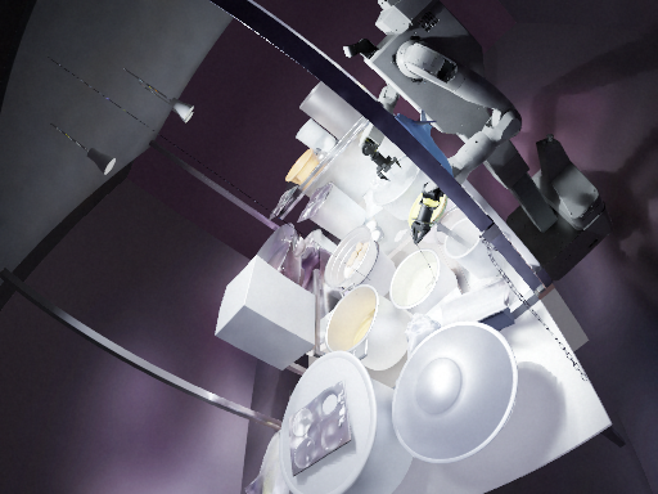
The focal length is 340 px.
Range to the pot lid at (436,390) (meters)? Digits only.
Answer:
0.8
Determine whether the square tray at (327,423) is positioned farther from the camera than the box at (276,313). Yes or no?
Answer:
no
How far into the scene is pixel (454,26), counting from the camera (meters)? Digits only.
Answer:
1.0
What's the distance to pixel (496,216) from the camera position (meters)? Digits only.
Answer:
1.2
